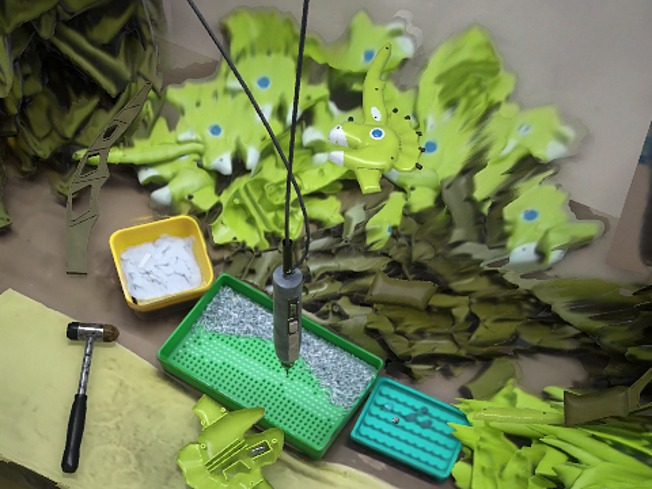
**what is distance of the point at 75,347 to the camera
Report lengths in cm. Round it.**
193

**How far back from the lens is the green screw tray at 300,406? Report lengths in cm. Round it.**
188

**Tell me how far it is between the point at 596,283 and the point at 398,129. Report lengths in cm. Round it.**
34

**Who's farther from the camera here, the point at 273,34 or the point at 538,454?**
point at 273,34

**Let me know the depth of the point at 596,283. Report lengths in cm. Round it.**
201

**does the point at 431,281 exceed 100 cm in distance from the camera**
Yes.

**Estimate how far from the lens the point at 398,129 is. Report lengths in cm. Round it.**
209

